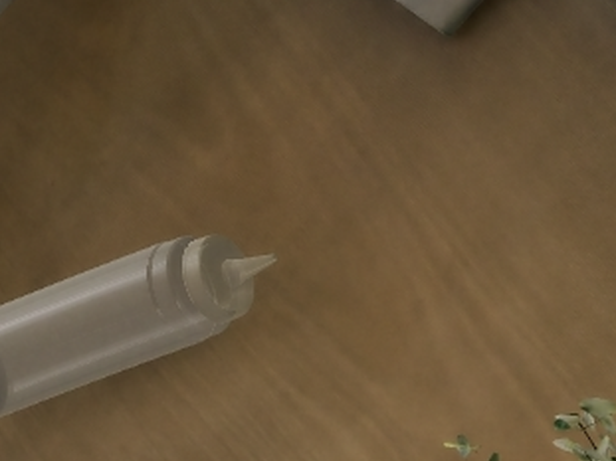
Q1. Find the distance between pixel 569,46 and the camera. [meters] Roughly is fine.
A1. ~2.3 m

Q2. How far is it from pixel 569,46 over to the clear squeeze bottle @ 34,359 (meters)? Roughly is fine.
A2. ~0.3 m

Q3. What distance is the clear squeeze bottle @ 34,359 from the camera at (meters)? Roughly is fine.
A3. ~2.4 m

